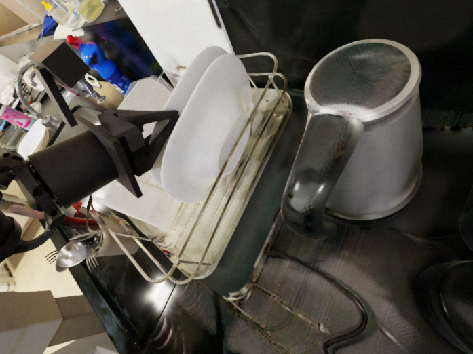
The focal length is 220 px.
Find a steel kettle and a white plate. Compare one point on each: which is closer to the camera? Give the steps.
Steel kettle: at (359, 164), depth ~ 20.4 cm
White plate: at (201, 125), depth ~ 28.4 cm
Compare the depths: 20.4 < 28.4
Answer: steel kettle
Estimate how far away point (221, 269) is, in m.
0.41
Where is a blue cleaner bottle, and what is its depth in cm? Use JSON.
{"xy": [96, 53], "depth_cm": 64.1}
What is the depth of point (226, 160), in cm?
33.0
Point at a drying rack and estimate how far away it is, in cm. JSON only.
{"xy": [198, 232], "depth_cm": 43.3}
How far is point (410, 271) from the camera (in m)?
0.29
